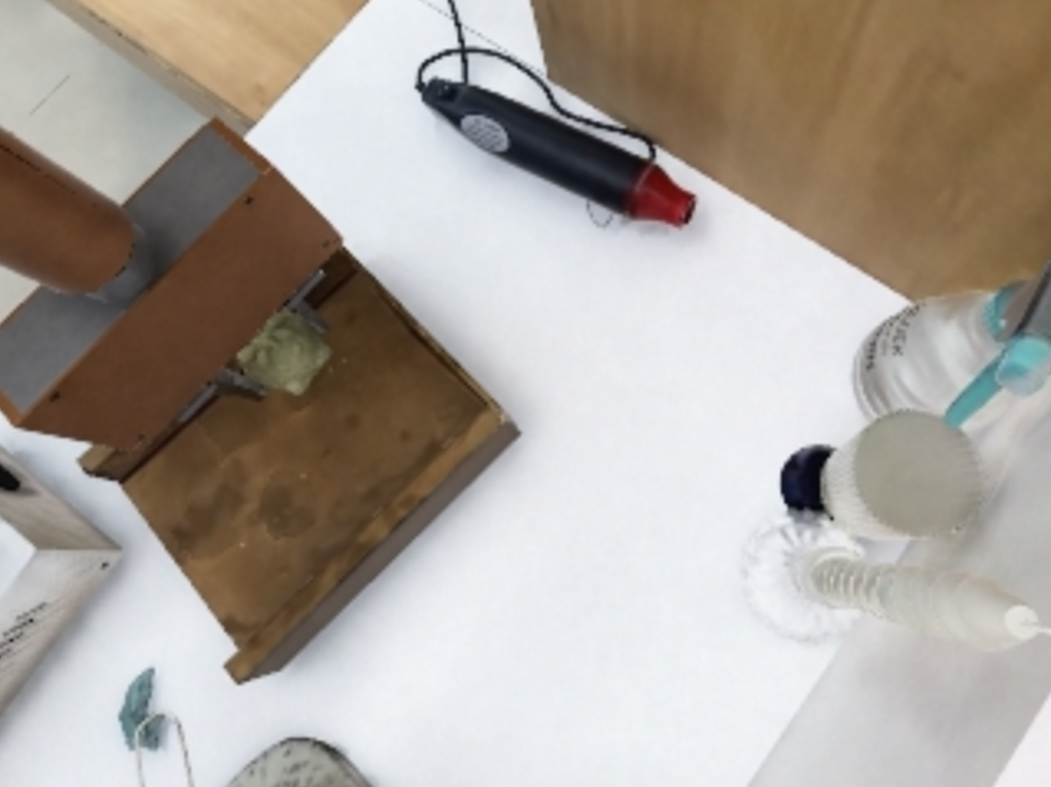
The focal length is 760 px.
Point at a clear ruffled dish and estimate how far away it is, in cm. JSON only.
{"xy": [802, 538], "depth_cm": 47.6}
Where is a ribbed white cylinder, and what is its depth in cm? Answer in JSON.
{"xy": [924, 475], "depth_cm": 40.0}
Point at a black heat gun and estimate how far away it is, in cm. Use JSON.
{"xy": [644, 179], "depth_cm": 51.7}
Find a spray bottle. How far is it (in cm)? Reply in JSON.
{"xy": [983, 334], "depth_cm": 38.2}
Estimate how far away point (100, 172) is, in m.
1.587
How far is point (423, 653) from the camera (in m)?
0.502
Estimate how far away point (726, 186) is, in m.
0.563
